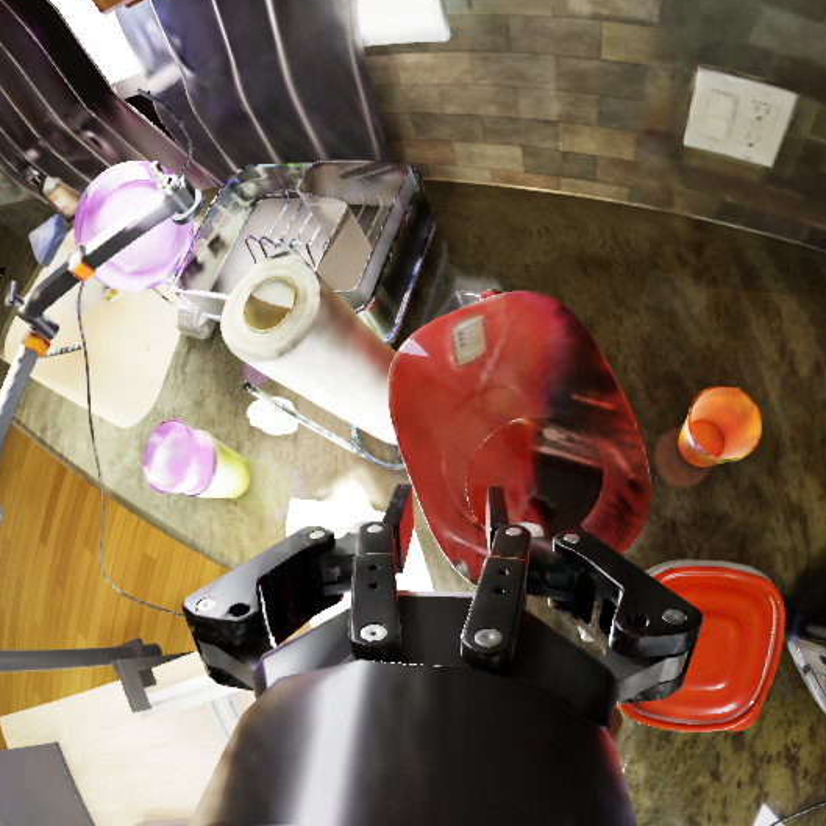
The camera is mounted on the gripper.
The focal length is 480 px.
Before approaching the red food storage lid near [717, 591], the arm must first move twenty-three centimetres right and seventeen centimetres down.
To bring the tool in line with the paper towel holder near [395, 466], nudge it left.
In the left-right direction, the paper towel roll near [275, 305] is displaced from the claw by fourteen centimetres left.
